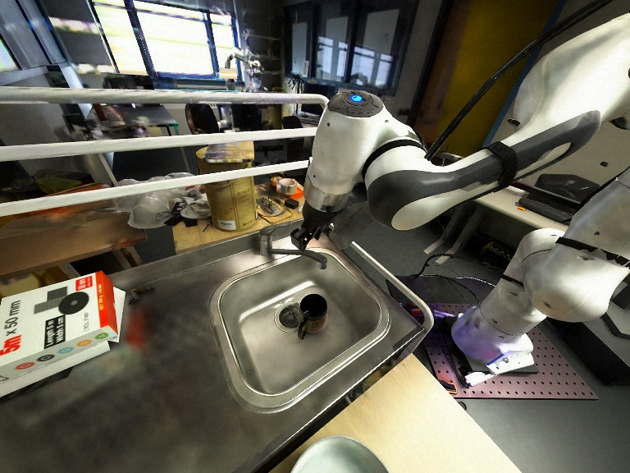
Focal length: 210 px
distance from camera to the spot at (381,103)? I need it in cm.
Approx. 27.6 centimeters.
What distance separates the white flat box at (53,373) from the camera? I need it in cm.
Approx. 44.6 centimeters.
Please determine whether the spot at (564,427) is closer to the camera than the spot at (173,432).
No.
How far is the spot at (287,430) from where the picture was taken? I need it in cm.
Approx. 40.4 centimeters.
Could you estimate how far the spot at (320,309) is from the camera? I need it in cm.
Approx. 75.1 centimeters.
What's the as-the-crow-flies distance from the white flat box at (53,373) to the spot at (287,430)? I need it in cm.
Approx. 50.1 centimeters.
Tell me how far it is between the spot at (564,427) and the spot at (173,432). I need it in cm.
Approx. 94.6 centimeters.
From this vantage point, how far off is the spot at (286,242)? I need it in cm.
Approx. 83.4 centimeters.
